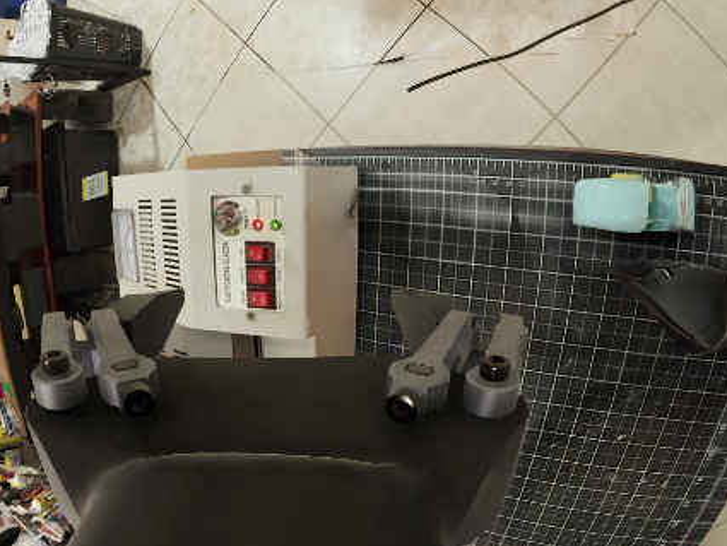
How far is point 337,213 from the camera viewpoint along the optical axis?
0.298 m

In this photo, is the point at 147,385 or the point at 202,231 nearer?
the point at 147,385

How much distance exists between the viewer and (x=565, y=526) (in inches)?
11.96

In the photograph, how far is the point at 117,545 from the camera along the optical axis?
2.6cm

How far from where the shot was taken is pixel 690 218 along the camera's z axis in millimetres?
213

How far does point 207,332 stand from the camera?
0.300 m

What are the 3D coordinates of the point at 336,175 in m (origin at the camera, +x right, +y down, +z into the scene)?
(-0.019, -0.069, 0.290)

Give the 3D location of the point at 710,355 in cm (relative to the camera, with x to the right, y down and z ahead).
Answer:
(25.7, 6.4, 23.2)

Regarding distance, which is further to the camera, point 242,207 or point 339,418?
point 242,207

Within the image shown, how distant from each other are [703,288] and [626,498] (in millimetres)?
197

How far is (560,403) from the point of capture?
0.291 m

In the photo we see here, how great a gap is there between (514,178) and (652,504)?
0.300 meters

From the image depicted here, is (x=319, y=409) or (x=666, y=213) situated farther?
(x=666, y=213)

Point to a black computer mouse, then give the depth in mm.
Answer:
(703, 300), 192 mm

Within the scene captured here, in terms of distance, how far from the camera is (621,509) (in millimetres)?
279

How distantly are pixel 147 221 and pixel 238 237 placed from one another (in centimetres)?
8.6

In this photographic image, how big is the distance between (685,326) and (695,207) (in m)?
0.088

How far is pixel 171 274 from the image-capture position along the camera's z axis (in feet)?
0.954
